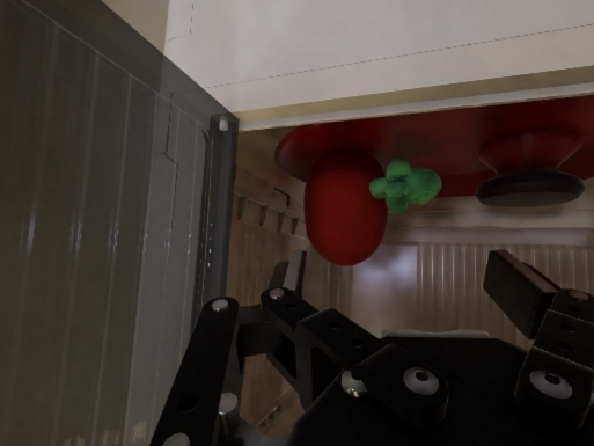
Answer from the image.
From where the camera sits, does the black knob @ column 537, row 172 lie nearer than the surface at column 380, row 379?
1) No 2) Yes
1)
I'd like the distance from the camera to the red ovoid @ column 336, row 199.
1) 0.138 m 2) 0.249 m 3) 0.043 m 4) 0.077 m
2)
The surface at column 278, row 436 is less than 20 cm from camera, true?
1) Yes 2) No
2)
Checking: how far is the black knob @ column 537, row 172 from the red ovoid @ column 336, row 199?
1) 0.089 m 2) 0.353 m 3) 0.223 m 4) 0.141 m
4)
